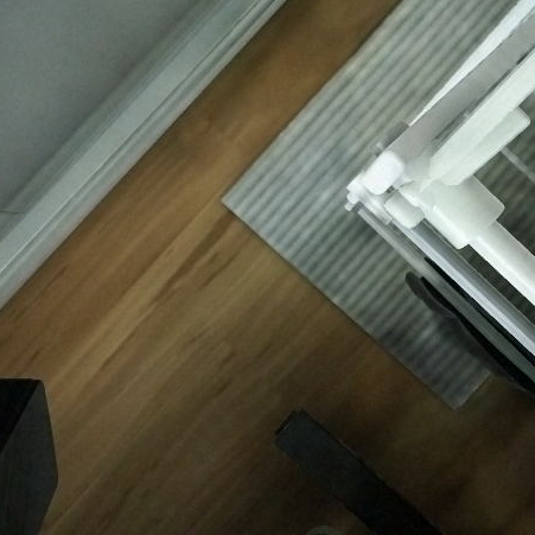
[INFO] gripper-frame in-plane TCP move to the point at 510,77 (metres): right by 0.06 and up by 0.02
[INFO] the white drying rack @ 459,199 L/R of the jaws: right
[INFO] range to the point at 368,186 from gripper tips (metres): 0.14
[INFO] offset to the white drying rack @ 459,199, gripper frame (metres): right by 0.04, down by 0.02 and forward by 0.14
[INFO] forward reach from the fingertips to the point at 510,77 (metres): 0.15
